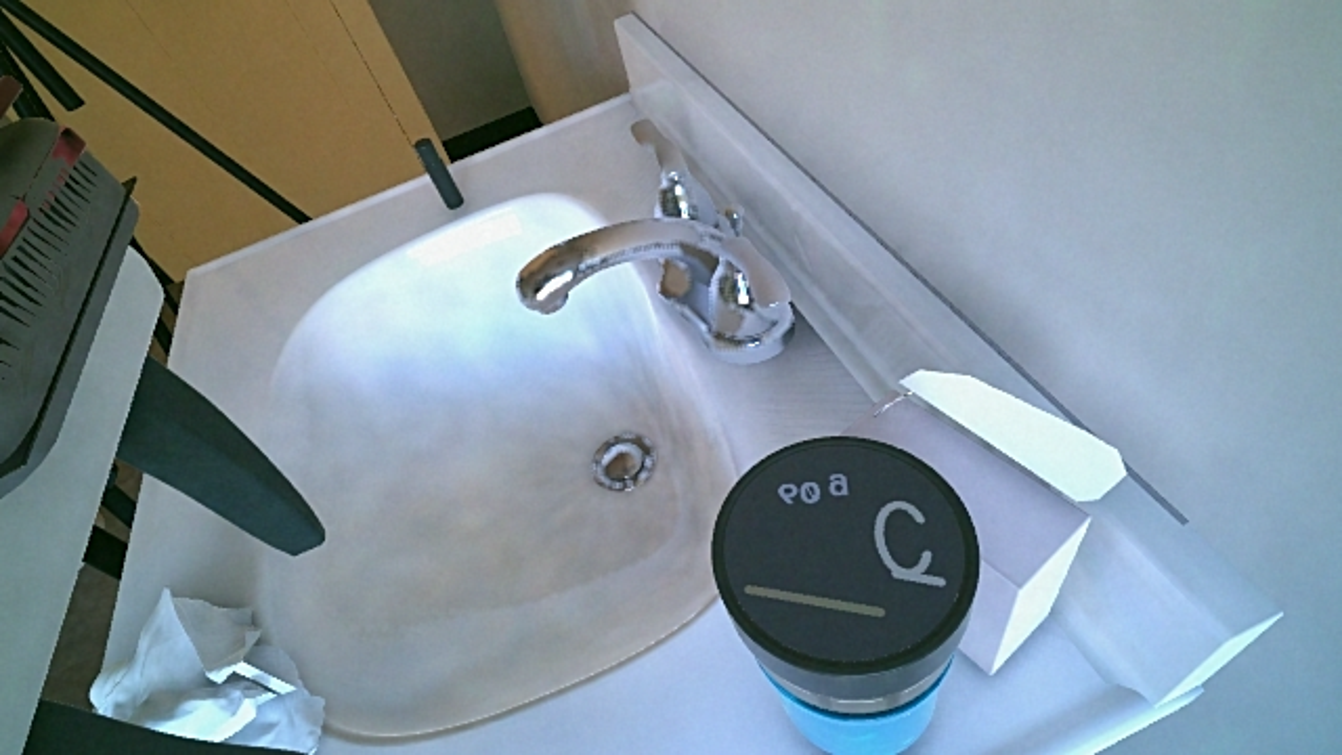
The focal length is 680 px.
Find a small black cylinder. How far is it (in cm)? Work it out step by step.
Pixel: (422, 145)
Edge pixels: (420, 138), (457, 207)
Size in pixels = √((457 - 420)² + (207 - 138)²) = 78 px
Physical size ≈ 6.4 cm
Distance from the camera = focal length · physical size / size in pixels = 680 · 6.4 / 78 = 55.8 cm
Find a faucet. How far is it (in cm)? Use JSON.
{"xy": [563, 271], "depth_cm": 40.0}
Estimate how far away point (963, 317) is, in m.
0.313
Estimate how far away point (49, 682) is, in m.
1.312
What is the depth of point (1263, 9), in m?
0.151
